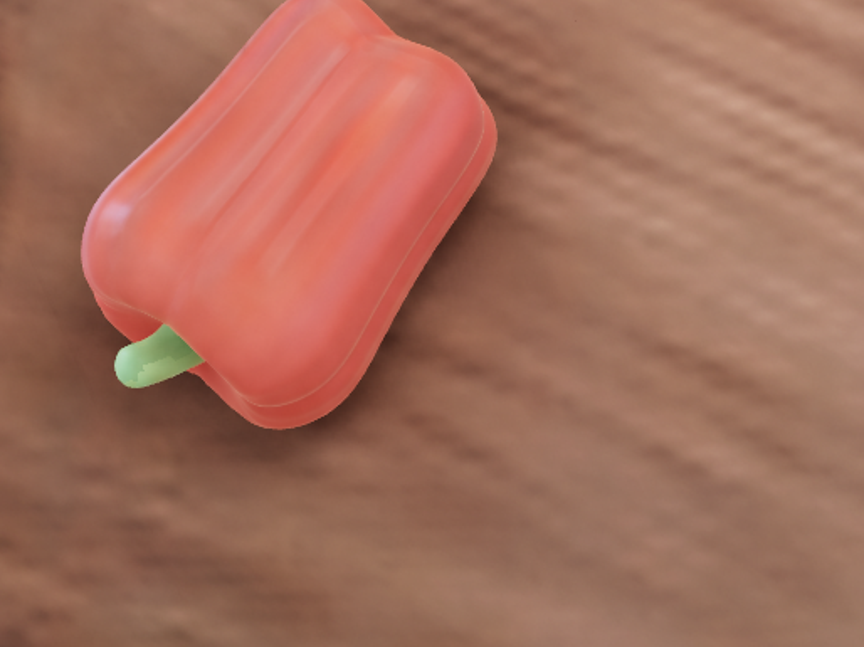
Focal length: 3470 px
Does the width of the red bell pepper exceed 110 millimetres? Answer yes or no.
=> no
Range to the red bell pepper? Use a full sentence.
=> The depth of the red bell pepper is 532 millimetres.
